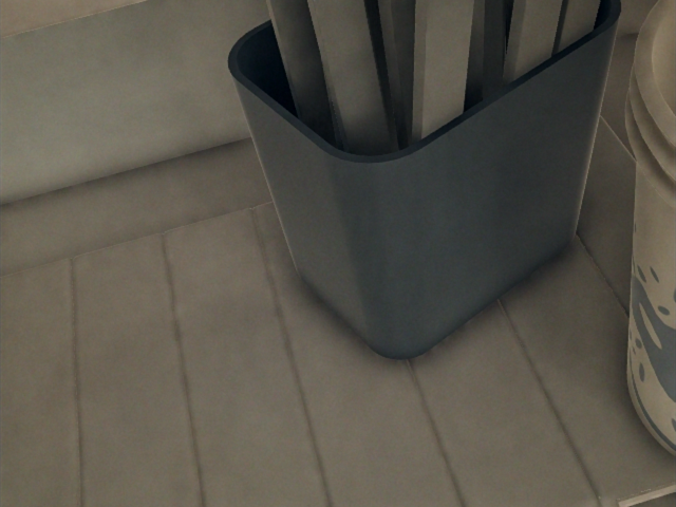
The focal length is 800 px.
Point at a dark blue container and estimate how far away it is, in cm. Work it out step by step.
Pixel: (488, 220)
Edge pixels: (270, 193), (587, 175)
Apparent size = √((587 − 270)² + (193 − 175)²) = 318 px
Physical size ≈ 8.0 cm
Distance = focal length × physical size / apparent size = 800 × 8.0 / 318 = 20.1 cm
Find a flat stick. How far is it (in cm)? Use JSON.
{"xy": [444, 94], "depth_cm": 15.0}
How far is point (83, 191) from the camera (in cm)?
27.4
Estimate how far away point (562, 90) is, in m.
0.174
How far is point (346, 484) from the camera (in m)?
0.191
